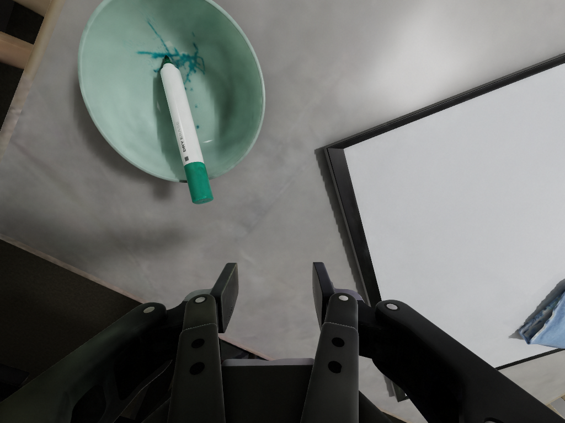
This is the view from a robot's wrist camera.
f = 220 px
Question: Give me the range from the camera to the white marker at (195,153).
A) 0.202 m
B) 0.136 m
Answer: A) 0.202 m

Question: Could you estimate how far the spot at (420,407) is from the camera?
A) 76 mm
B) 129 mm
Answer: A) 76 mm

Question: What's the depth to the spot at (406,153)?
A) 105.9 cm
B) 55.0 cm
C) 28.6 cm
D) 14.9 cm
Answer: C) 28.6 cm

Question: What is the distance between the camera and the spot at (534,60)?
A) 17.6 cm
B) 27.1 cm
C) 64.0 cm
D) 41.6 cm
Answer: B) 27.1 cm

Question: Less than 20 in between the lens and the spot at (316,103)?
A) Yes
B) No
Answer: A) Yes

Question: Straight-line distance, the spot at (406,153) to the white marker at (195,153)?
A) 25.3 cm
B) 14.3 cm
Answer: A) 25.3 cm

